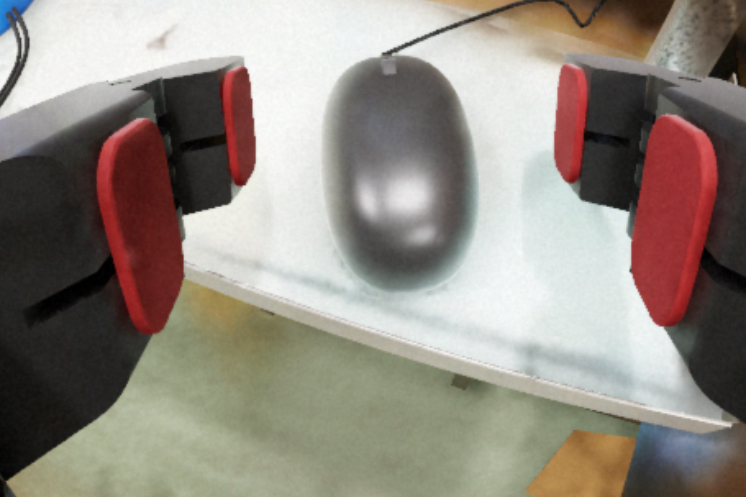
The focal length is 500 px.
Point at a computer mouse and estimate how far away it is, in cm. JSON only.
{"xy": [404, 151], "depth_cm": 16.4}
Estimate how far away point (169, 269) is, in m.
0.085
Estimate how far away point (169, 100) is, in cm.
11.6
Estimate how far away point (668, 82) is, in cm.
9.6
